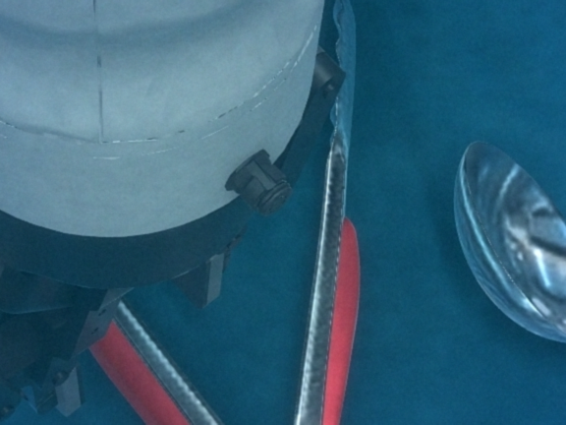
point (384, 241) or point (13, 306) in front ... point (13, 306)
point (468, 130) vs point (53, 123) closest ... point (53, 123)
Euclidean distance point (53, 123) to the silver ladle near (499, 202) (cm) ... 32.2
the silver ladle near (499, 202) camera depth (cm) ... 68.8
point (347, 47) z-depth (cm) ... 70.7
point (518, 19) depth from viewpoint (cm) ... 76.0
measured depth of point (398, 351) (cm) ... 67.0
